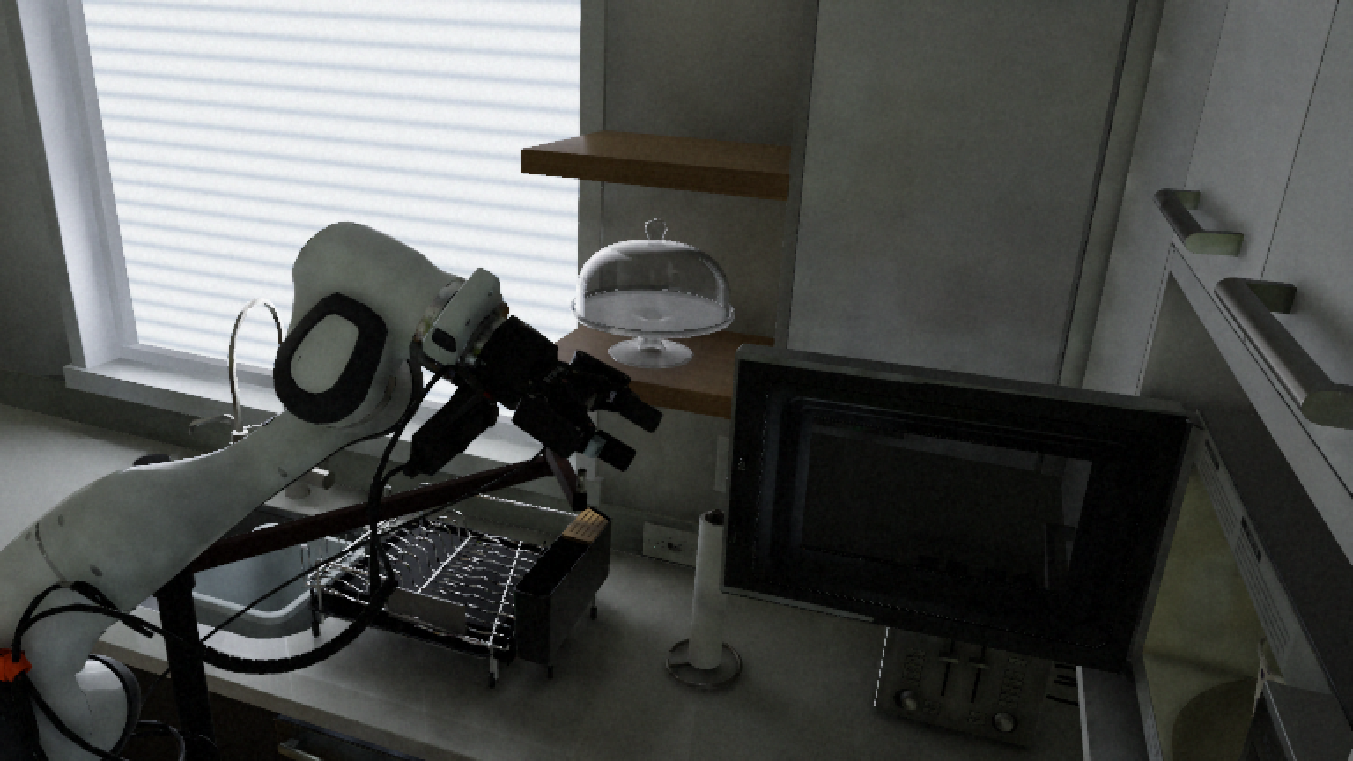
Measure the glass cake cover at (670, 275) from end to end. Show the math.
Real size ≈ 23.9 cm
Endpoints: (580, 275), (725, 275)
Size in pixels = 725 - 580 = 145 px
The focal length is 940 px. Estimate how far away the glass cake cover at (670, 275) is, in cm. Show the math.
Depth = focal length · real size / size in pixels = 940 · 23.9 / 145 = 154.9 cm
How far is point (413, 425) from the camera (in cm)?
218.5
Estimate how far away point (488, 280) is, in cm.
77.4
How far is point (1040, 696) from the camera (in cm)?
148.8
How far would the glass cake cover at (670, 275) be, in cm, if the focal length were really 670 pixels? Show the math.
Depth = focal length · real size / size in pixels = 670 · 23.9 / 145 = 110.4 cm
